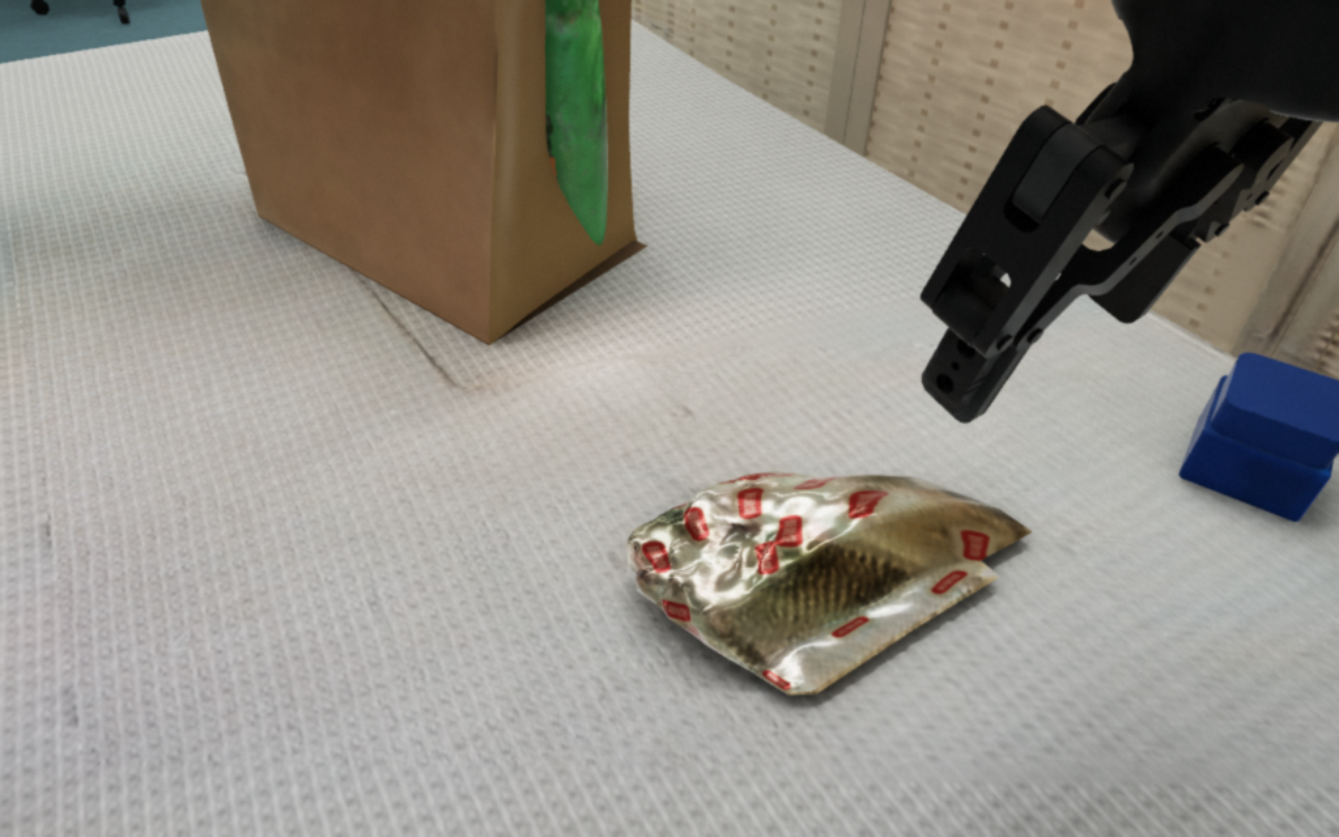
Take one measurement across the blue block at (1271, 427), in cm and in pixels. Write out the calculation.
True size ~ 8.2 cm
Endpoints: (1244, 502), (1295, 366)
Size in the image = sqrt((1295 - 1244)**2 + (502 - 366)**2) = 145 px
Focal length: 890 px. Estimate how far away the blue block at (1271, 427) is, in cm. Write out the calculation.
Distance = focal length * true size / size in the image = 890 * 8.2 / 145 = 50.3 cm
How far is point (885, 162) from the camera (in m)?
0.975
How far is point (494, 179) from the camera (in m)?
0.538
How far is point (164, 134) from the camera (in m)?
0.846
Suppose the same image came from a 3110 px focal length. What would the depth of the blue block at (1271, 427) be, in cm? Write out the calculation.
Distance = focal length * true size / size in the image = 3110 * 8.2 / 145 = 175.9 cm
